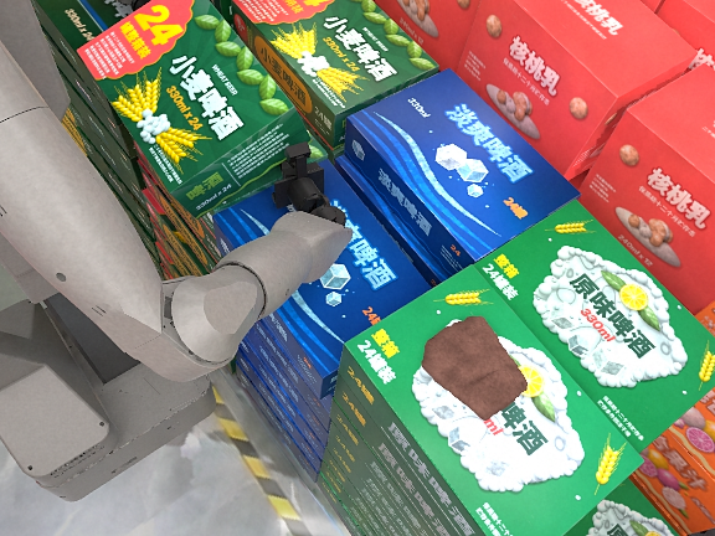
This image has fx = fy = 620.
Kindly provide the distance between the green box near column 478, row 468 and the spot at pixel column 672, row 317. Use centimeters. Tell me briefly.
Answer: I'd say 45.7 centimeters.
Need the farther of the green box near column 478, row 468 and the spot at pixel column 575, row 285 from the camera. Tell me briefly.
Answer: Probably the spot at pixel column 575, row 285.
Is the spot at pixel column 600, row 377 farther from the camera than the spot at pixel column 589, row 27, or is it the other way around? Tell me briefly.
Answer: The spot at pixel column 589, row 27 is more distant.
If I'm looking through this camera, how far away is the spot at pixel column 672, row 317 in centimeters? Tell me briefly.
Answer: 105.4 centimeters, roughly.
